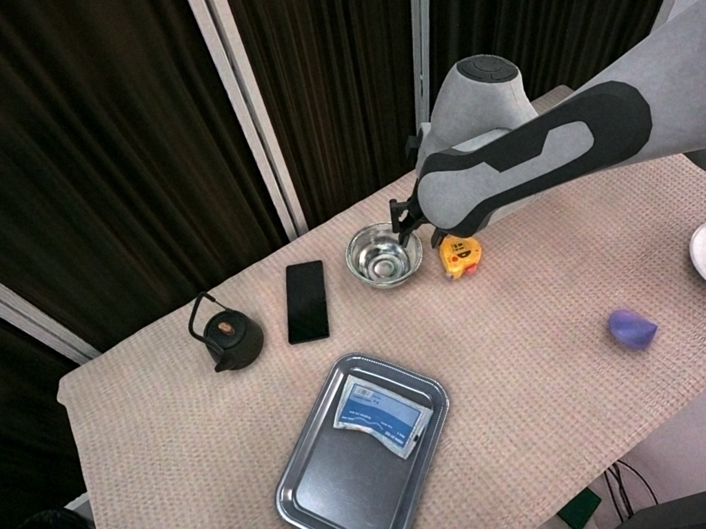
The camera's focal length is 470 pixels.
Measured point to point, the steel bowl seen at (368, 263) and the black smartphone seen at (303, 306) are 15 centimetres apart.
The direct distance between the surface at (376, 381) and the steel tray seen at (334, 470) works out to 15 centimetres.
Seen from the camera, the black teapot seen at (241, 354) lies at a depth of 76 centimetres.
The camera is separated from the surface at (106, 379) by 82 centimetres.
The picture puts the steel tray seen at (334, 470) at a depth of 69 centimetres.
Between the surface at (154, 488) and the black smartphone seen at (303, 306), the one lying at greater depth is the black smartphone seen at (303, 306).
